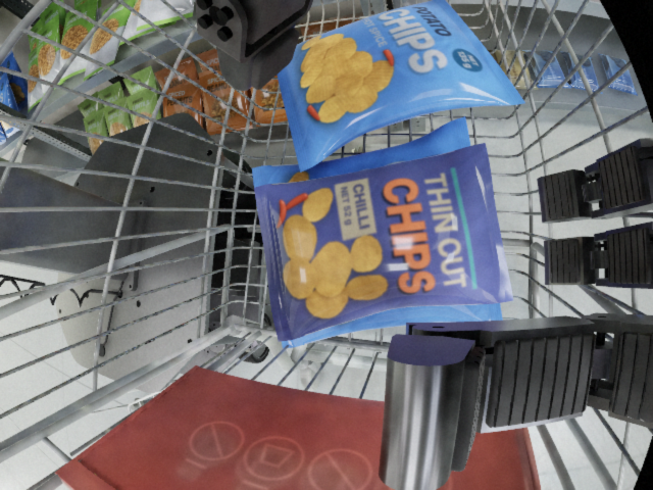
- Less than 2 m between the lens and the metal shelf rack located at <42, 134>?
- Yes.
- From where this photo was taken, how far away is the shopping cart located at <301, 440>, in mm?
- It's 184 mm away.
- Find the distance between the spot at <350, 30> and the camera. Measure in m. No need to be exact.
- 0.32 m.
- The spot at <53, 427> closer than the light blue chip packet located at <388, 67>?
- Yes.
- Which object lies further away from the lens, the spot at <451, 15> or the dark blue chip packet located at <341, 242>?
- The farther one is the spot at <451, 15>.
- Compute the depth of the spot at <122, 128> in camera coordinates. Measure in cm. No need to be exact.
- 94 cm.
